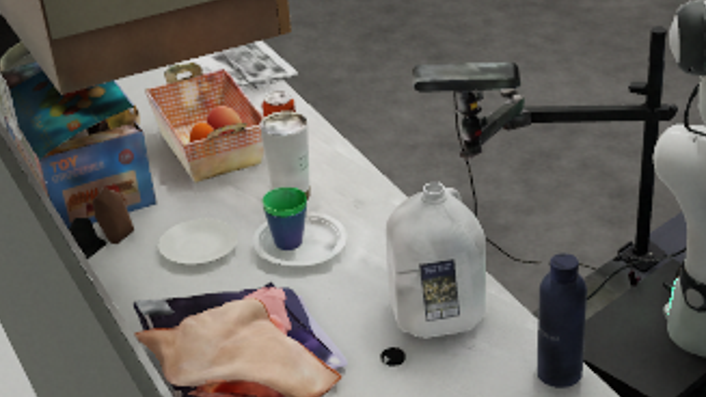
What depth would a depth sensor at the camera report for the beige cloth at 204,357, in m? 1.94m
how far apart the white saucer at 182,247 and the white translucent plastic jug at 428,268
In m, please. 0.55m
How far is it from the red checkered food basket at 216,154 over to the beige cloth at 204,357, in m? 0.63m
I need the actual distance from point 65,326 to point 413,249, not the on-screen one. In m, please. 0.75m
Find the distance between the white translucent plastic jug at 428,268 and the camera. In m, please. 1.96m
